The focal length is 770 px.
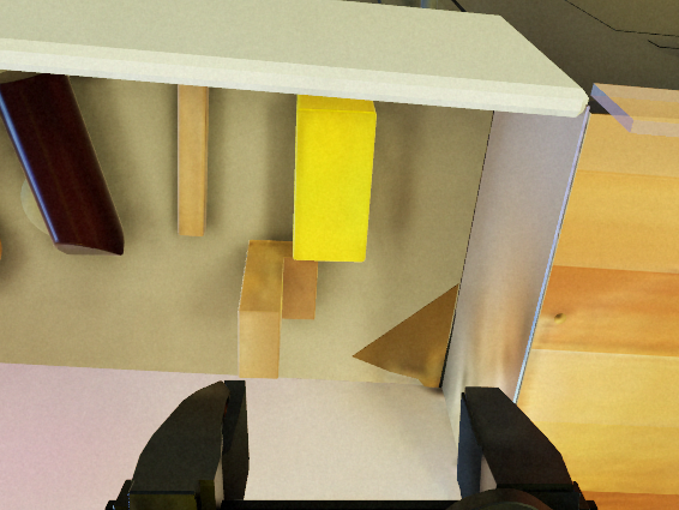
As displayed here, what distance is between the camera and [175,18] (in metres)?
0.237

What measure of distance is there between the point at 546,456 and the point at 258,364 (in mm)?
149

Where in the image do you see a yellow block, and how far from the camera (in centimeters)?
(324, 178), 28.2 centimeters

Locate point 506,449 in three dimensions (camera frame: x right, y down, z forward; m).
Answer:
(0.034, 0.040, 0.157)

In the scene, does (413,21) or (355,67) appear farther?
(413,21)

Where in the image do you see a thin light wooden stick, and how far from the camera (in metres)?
[186, 105], 0.287 metres

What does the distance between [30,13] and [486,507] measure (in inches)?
7.25

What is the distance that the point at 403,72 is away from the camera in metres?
0.205

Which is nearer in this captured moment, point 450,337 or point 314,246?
point 314,246

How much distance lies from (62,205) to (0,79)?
0.048 metres

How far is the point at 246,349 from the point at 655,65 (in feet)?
0.734

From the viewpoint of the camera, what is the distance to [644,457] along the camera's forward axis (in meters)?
0.267

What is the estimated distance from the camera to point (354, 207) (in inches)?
11.33

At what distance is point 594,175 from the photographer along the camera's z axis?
0.217 metres

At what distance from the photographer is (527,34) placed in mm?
384

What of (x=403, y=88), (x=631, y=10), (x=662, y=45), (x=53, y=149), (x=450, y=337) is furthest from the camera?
(x=631, y=10)

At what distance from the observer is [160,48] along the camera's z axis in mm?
202

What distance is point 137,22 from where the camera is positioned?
8.94 inches

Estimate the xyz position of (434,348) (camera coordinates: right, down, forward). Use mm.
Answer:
(44, 43, 354)
